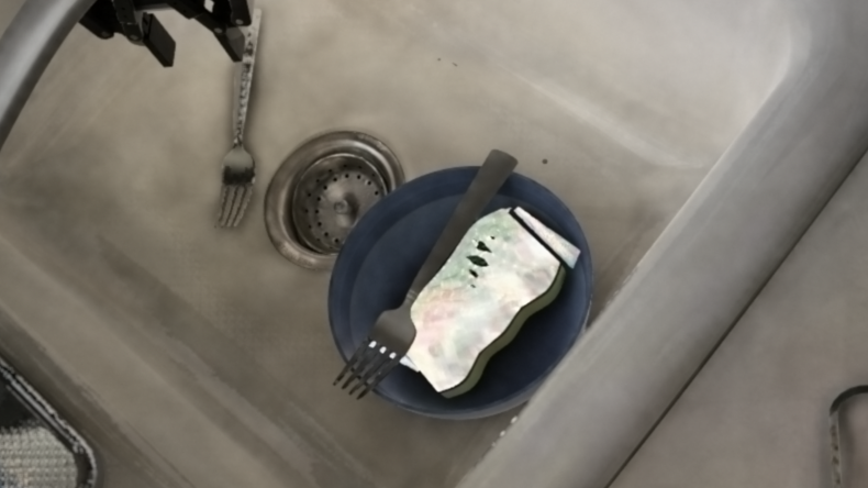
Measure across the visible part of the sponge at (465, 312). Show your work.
Physical size ≈ 11.5 cm
Endpoints: (414, 369), (534, 238)
Apparent size = √((534 - 414)² + (369 - 238)²) = 178 px
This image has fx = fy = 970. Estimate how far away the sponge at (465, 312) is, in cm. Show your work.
Distance from the camera = focal length × physical size / apparent size = 970 × 11.5 / 178 = 62.7 cm
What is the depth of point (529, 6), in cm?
67.6
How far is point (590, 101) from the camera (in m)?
0.688
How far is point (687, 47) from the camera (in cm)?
58.7
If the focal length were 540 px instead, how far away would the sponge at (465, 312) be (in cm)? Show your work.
Distance from the camera = focal length × physical size / apparent size = 540 × 11.5 / 178 = 34.9 cm
